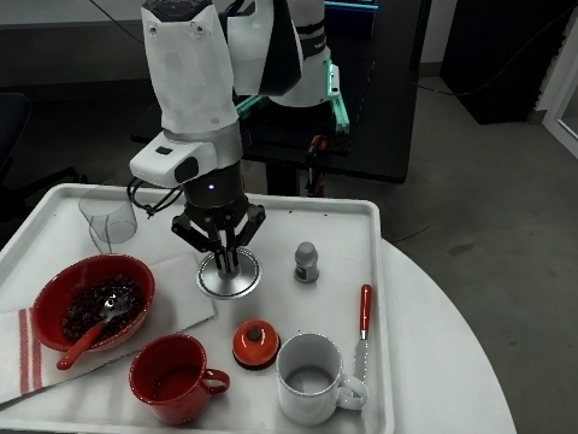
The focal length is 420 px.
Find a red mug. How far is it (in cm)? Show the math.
Pixel: (155, 376)
Opposite edges: (147, 346), (202, 409)
Apparent size = √((202 − 147)² + (409 − 346)²) = 84 px
Physical size ≈ 11.0 cm
Distance from the camera = focal length × physical size / apparent size = 420 × 11.0 / 84 = 55.0 cm
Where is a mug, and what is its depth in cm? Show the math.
Pixel: (312, 359)
Opposite edges: (302, 332), (330, 415)
Apparent size = √((330 − 302)² + (415 − 332)²) = 88 px
Physical size ≈ 11.6 cm
Distance from the camera = focal length × physical size / apparent size = 420 × 11.6 / 88 = 55.4 cm
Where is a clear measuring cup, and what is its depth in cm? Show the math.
Pixel: (110, 201)
Opposite edges: (97, 186), (121, 243)
Apparent size = √((121 − 97)² + (243 − 186)²) = 62 px
Physical size ≈ 10.8 cm
Distance from the camera = focal length × physical size / apparent size = 420 × 10.8 / 62 = 73.2 cm
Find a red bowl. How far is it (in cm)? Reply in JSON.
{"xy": [60, 288], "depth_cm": 62.8}
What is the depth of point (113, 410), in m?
0.55
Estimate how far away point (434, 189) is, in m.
2.01
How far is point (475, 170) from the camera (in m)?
2.12
